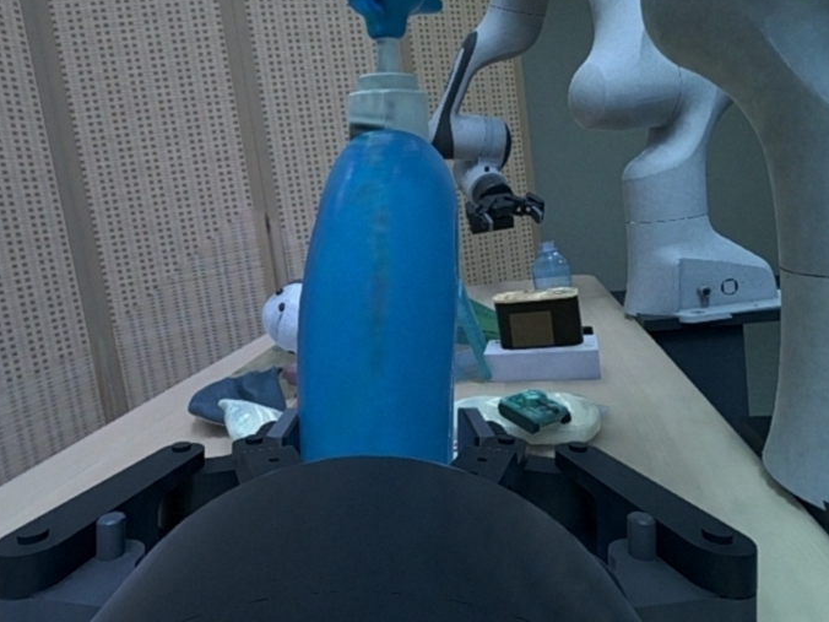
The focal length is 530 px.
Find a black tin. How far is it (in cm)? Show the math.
Location: (562, 309)
Edge pixels: (496, 323), (581, 315)
Size in the image = √((581 − 496)² + (323 − 315)²) = 85 px
Actual size ≈ 9.6 cm
Distance from the camera = focal length × actual size / size in the image = 530 × 9.6 / 85 = 59.9 cm
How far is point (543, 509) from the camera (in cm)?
14.0
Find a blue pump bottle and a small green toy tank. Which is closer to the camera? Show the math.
Blue pump bottle: at (384, 178), depth ≈ 17.1 cm
Small green toy tank: at (518, 406), depth ≈ 46.3 cm
Compare the depths: 17.1 < 46.3
Answer: blue pump bottle
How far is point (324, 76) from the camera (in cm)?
153.5
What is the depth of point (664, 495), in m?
0.114
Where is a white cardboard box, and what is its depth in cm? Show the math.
Location: (561, 366)
Edge pixels: (485, 360), (599, 357)
Size in the image = √((599 − 485)² + (360 − 357)²) = 114 px
Actual size ≈ 12.7 cm
Distance from the camera = focal length × actual size / size in the image = 530 × 12.7 / 114 = 59.0 cm
